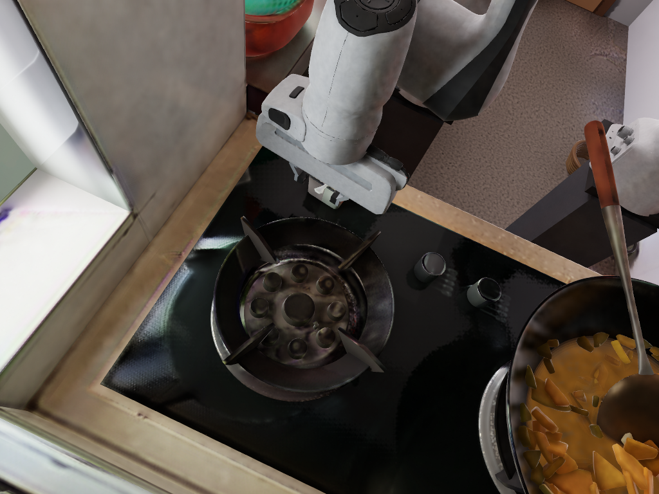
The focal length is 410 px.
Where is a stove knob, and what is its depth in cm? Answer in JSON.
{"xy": [479, 293], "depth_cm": 60.0}
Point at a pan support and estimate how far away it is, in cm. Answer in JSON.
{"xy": [306, 228], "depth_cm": 59.0}
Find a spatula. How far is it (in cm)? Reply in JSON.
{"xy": [635, 393], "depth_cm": 45.0}
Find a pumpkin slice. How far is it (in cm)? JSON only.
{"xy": [551, 387], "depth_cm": 47.1}
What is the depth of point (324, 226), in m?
0.59
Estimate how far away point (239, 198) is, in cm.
63.5
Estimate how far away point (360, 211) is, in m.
0.67
